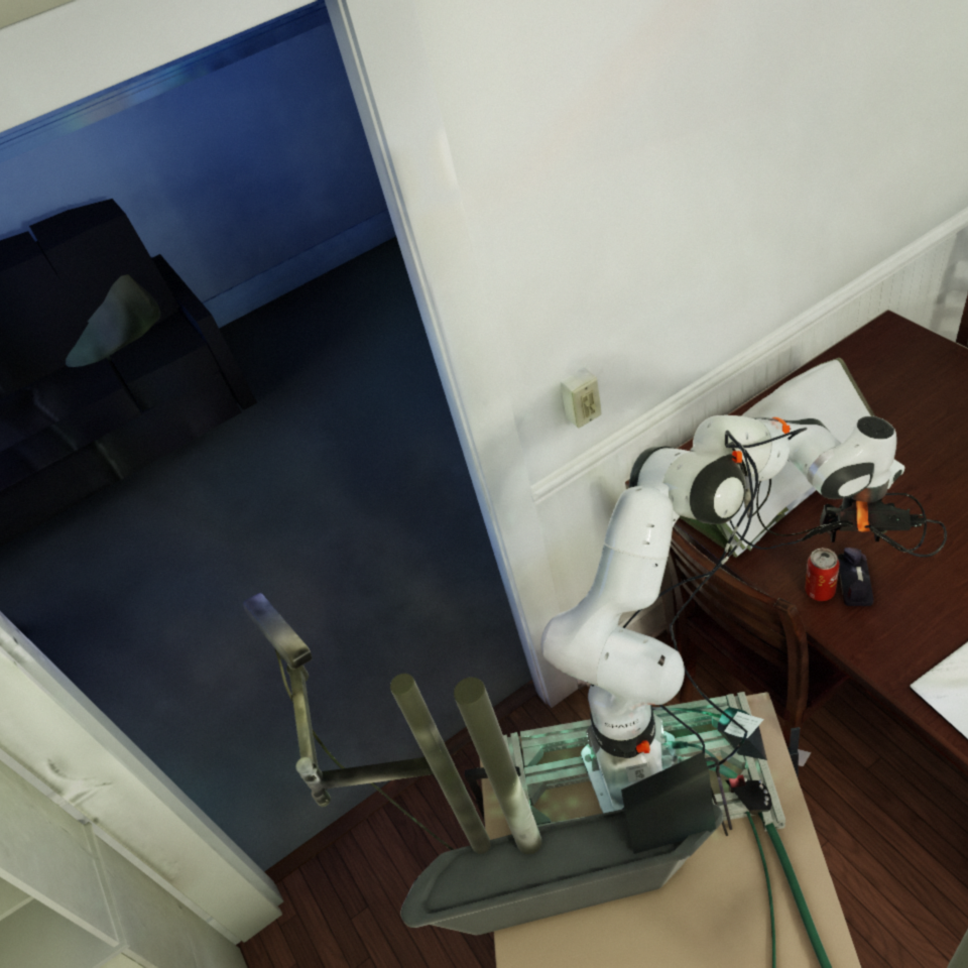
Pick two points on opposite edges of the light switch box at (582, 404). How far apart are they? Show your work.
Real size ≈ 12.7 cm
Edges: (577, 371), (586, 424)
Apparent size = √((586 - 577)² + (424 - 371)²) = 54 px
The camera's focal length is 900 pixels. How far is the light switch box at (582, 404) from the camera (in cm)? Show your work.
Depth = focal length · real size / apparent size = 900 · 12.7 / 54 = 211.7 cm
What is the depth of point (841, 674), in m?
2.223
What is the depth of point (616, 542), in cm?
148.6
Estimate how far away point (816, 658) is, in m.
2.263
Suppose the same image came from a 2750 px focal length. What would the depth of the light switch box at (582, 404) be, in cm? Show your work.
Depth = focal length · real size / apparent size = 2750 · 12.7 / 54 = 646.8 cm
